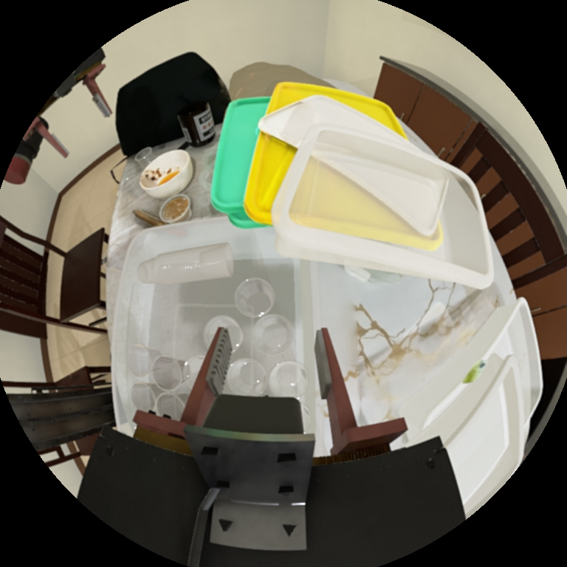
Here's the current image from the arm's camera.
[request] Where along the depth axis is the white bowl at <165, 172>, counting from the camera?
a) 627 millimetres
b) 1202 millimetres
c) 170 millimetres
d) 327 millimetres
[reply] d
[request] Camera distance of the translucent box at <439, 213>?
a) 114 millimetres
b) 177 millimetres
[reply] b
[request] the depth at the clear cup at <139, 361>?
a) 393 millimetres
b) 220 millimetres
c) 1261 millimetres
d) 704 millimetres
[reply] b
[request] Range to point <84, 255>?
a) 703 millimetres
b) 381 millimetres
[reply] a
